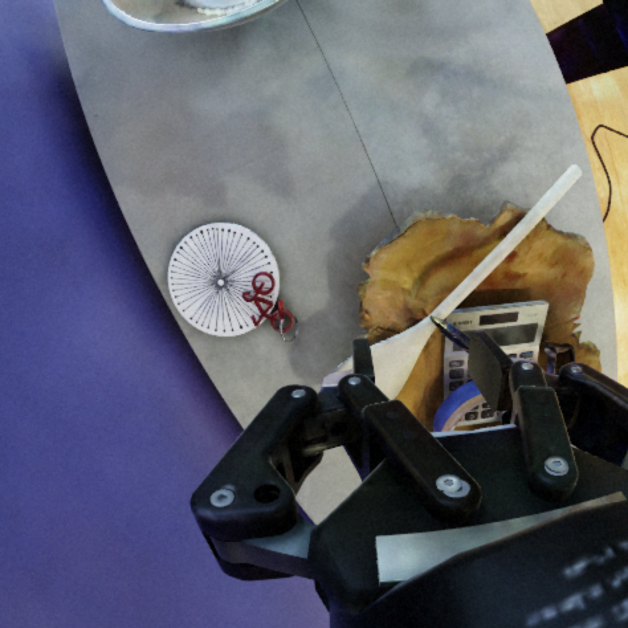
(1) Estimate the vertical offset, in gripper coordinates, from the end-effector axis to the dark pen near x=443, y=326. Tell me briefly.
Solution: Shift 25mm down.
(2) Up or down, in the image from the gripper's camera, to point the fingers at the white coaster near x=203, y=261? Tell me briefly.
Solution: Looks like up.
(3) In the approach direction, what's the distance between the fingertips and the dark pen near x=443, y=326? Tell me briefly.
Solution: 104mm.
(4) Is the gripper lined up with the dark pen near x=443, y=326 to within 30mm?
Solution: no
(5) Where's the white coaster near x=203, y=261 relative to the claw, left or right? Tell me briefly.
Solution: The answer is left.
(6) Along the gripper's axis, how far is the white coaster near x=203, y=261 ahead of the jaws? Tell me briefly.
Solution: Approx. 150mm.
